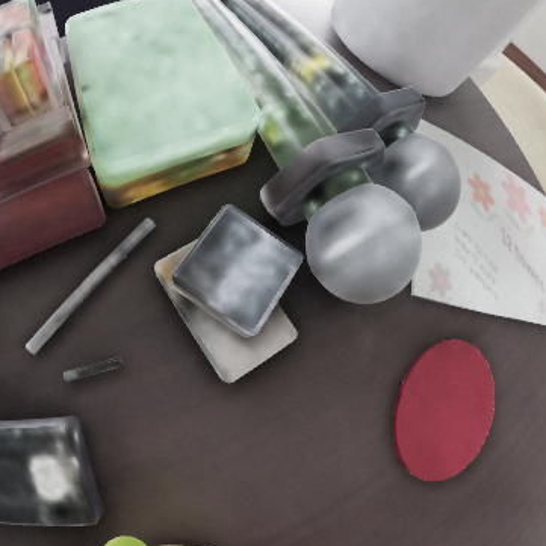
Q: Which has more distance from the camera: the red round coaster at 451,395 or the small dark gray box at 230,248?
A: the red round coaster
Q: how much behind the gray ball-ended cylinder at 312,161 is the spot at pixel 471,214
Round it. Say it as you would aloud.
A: nine centimetres
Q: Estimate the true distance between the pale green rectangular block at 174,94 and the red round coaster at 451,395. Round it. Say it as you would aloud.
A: twenty-three centimetres
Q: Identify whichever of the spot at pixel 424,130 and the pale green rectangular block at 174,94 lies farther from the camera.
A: the spot at pixel 424,130
